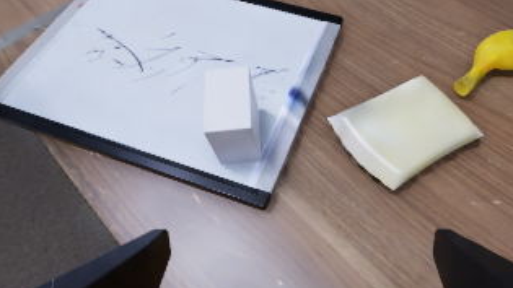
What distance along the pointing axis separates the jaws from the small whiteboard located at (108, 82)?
8.6 in.
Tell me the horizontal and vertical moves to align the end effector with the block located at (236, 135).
1.8 in left / 0.0 in up.
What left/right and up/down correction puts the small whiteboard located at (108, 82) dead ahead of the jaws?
7.1 in left / 1.0 in up.
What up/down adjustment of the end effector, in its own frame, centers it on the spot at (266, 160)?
1.2 in down.
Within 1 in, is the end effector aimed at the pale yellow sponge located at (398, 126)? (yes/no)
No.
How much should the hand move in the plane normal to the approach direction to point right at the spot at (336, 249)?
0.9 in right / 3.4 in down.
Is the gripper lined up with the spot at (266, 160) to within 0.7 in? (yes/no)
No.
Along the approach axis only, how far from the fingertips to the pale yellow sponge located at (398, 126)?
6.9 in.
